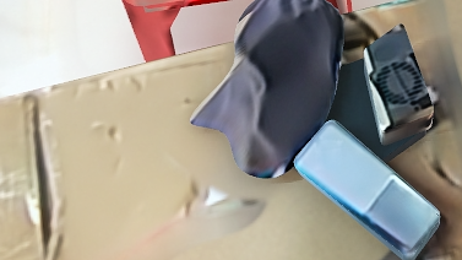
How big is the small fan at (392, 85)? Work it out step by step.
Actual span ≈ 8.8 cm
Endpoints: (376, 39), (411, 135)
Apparent span = √((411 − 376)² + (135 − 39)²) = 102 px
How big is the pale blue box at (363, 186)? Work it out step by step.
Actual span ≈ 12.9 cm
Endpoints: (310, 140), (427, 242)
Apparent span = √((427 − 310)² + (242 − 140)²) = 155 px
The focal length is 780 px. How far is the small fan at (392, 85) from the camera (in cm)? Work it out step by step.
Distance = focal length × actual span / apparent span = 780 × 8.8 / 102 = 67.3 cm
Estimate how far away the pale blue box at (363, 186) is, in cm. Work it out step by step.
Distance = focal length × actual span / apparent span = 780 × 12.9 / 155 = 64.9 cm
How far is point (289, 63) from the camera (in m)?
0.659
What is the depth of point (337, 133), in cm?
65.7
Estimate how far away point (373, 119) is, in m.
0.689
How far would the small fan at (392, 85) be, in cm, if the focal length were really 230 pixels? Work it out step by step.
Distance = focal length × actual span / apparent span = 230 × 8.8 / 102 = 19.8 cm
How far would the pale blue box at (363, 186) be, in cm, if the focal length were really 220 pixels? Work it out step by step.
Distance = focal length × actual span / apparent span = 220 × 12.9 / 155 = 18.3 cm
